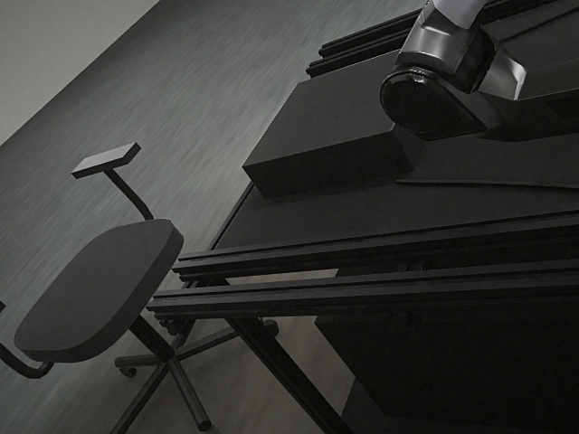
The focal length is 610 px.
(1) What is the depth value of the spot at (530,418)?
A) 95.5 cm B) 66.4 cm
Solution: A
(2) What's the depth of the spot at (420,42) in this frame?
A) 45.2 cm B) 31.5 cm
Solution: A
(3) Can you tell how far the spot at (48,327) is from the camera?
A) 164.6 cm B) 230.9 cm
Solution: A
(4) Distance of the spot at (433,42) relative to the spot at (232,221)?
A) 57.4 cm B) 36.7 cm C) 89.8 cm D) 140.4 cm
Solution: A
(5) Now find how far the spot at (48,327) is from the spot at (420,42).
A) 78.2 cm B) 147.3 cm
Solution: B
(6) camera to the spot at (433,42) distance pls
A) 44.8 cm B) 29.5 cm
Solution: A
